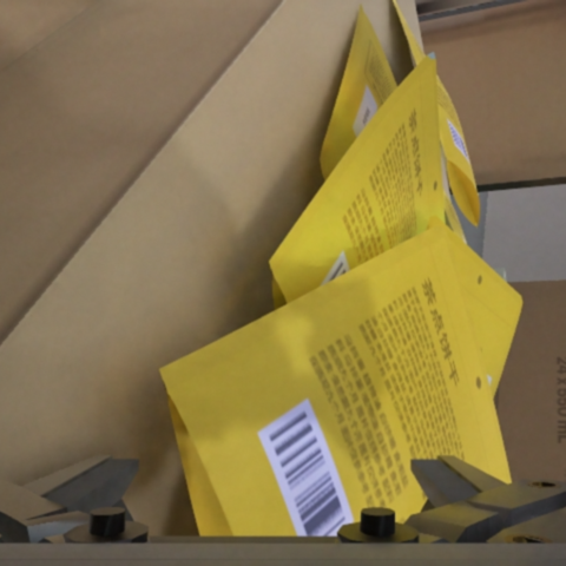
fingers to the point at (5, 217) forward along the gripper's pointing direction (cm)	1.6
tool-frame up/down offset to the point at (419, 397) (cm; use signs: + is down)	-2.2
offset from gripper axis to the point at (493, 277) (cm; positive means left and down)	(-12.4, -8.4)
lateral move to align with the point at (419, 397) (cm; use signs: + is left)	-5.3
jaw tips to the point at (419, 397) forward along the gripper's pointing direction (cm)	6.1
left-right and up-down from the gripper axis to the point at (5, 217) (cm; positive means left and down)	(9.0, -8.4)
the point at (493, 277) offset from fingertips along pointing direction (cm)	20.2
